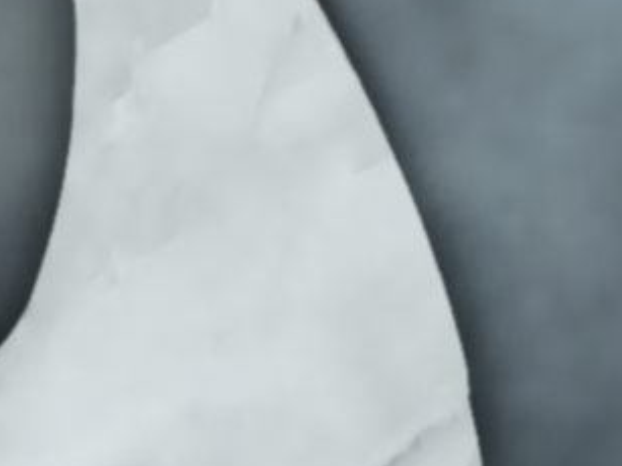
- the crumpled white tissue located at (146, 424) camera range (inches): 4.3
- estimated depth of the point at (554, 142) (inches): 4.7
- est. distance the point at (554, 142) to the crumpled white tissue located at (146, 424) (inches): 1.6
- distance camera to the point at (363, 280) (inches): 4.2
- the point at (102, 341) depth (from camera) (inches): 3.9
- the point at (13, 450) depth value (inches): 4.4
